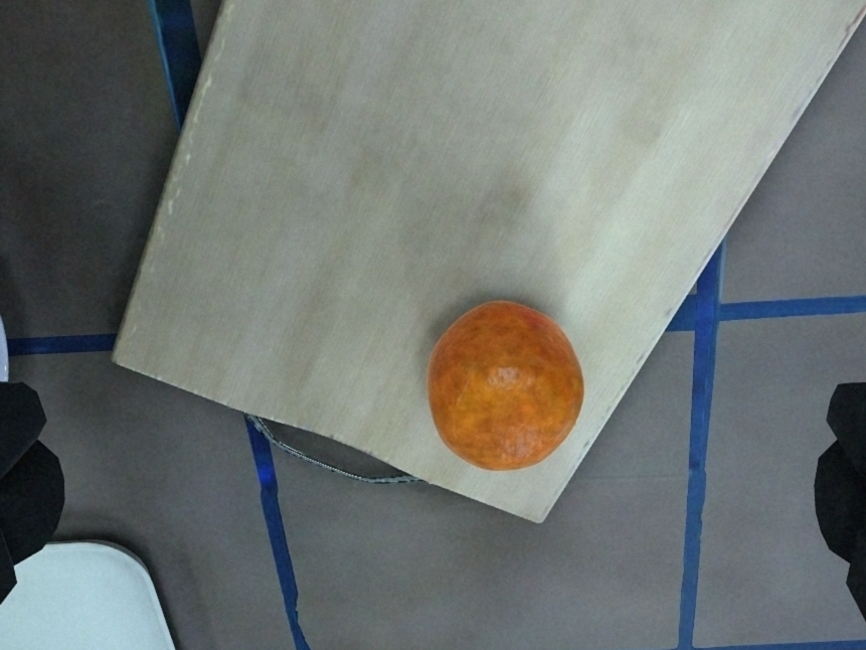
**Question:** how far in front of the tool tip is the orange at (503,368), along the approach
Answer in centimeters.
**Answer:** 22.4 cm.

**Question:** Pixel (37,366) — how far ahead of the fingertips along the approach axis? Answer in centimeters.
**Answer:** 29.9 cm.

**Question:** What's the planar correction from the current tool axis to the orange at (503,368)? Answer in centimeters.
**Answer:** Right by 0.3 cm; down by 11.9 cm.

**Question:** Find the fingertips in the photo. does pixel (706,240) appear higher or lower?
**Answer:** Higher.

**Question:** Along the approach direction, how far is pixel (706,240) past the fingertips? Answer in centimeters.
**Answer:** 29.0 cm.

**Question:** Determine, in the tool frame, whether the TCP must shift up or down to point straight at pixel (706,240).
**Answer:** Down.

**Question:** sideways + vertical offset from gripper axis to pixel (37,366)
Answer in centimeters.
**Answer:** Left by 23.9 cm; down by 16.0 cm.

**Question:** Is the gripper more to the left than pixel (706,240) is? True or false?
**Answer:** True.

